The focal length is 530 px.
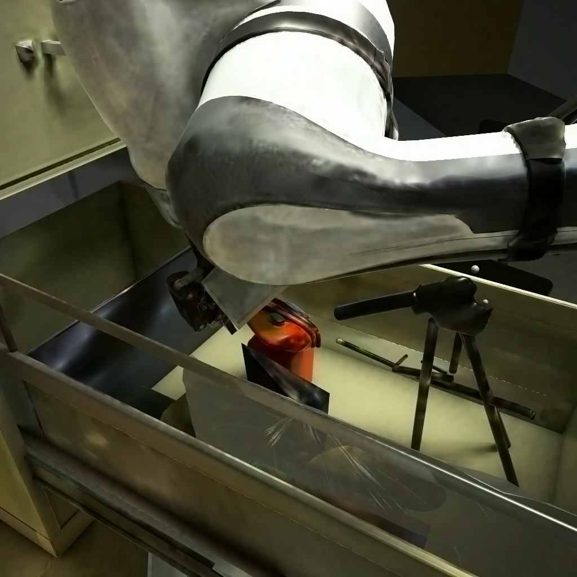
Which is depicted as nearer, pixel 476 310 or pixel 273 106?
pixel 273 106

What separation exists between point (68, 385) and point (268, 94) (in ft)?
1.048

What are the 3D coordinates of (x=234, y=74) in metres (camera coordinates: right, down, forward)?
(-0.024, -0.095, 0.236)

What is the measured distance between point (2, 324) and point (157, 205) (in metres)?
0.187

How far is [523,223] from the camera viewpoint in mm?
219

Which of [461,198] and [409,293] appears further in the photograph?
[409,293]

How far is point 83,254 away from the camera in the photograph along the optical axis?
2.459 feet

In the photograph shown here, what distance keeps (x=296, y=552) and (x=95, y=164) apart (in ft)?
2.112

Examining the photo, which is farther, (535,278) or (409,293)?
(535,278)

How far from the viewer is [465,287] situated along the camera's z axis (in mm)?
444

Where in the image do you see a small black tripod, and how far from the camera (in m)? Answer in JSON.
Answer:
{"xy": [464, 311], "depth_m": 0.453}

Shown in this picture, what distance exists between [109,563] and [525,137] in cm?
64.0

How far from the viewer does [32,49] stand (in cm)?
41.5

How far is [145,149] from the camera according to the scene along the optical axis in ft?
1.047

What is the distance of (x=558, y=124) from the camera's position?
20.9 cm

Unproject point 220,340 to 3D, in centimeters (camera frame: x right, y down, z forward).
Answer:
(-9.6, 7.2, 74.5)

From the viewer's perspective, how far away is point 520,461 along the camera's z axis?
58.4 cm

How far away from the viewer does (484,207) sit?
21.3 cm
